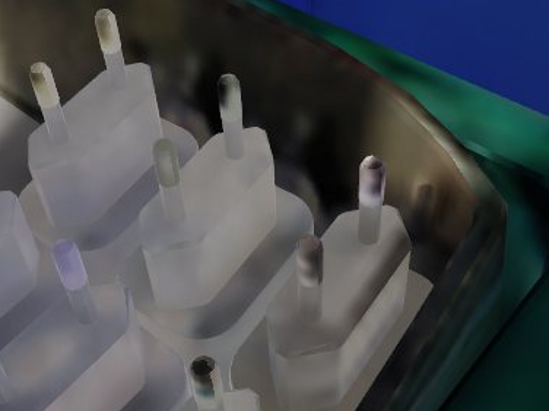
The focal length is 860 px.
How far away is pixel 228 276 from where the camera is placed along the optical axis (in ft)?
0.544

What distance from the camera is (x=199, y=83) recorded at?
194mm

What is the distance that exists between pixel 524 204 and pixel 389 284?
0.111 ft

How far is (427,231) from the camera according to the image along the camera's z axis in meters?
0.159

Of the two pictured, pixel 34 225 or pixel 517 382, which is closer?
pixel 517 382

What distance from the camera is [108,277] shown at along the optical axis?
180 millimetres

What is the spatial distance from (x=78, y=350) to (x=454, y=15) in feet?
2.598

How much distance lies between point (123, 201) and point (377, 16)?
0.792 m

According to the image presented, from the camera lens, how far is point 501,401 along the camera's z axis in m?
0.129

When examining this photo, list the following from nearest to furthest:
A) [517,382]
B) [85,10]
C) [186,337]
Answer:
[517,382], [186,337], [85,10]

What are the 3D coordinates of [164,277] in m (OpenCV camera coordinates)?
(-0.020, 0.013, 0.154)

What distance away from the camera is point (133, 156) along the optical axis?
0.587 feet

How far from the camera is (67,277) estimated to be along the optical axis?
12.8 cm

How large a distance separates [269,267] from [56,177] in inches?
1.77

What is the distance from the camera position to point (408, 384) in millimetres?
126

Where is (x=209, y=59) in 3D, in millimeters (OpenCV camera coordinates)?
(-14, -32, 189)

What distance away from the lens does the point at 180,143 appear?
191 mm

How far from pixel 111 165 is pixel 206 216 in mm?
31

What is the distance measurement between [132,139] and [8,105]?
0.098 m

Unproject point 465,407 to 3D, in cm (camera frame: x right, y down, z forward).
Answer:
(2.7, 2.9, 12.8)

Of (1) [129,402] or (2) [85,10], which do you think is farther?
(2) [85,10]

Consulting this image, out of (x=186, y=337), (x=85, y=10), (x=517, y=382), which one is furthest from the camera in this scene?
(x=85, y=10)
